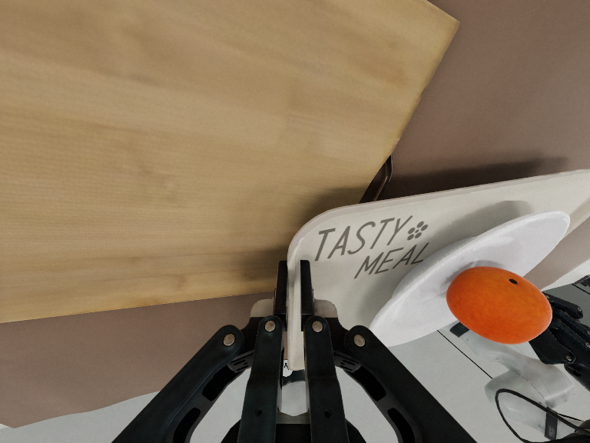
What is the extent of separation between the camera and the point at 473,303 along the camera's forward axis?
0.195 meters

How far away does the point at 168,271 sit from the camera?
15.5 centimetres

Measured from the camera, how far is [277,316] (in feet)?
0.328

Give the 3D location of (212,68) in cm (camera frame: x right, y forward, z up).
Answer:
(-3.8, 8.9, 7.1)

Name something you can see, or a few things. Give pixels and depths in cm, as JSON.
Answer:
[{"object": "orange", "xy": [473, 292], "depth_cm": 19.6}]

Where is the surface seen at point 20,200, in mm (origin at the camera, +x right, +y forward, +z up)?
(-141, 99, 11)

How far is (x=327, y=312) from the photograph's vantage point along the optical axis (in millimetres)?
102

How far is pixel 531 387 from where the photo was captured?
0.619 m

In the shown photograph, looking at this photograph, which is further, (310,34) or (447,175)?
(447,175)

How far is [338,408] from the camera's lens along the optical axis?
0.066 m

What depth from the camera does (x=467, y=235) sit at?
0.192 m

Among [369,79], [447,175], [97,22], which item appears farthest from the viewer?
[447,175]

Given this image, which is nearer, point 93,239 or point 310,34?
point 310,34

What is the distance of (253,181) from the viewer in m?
0.128

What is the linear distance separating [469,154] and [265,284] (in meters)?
0.248

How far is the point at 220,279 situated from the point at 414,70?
212 mm

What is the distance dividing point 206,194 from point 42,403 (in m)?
0.400

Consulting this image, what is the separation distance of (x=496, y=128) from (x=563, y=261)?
821 millimetres
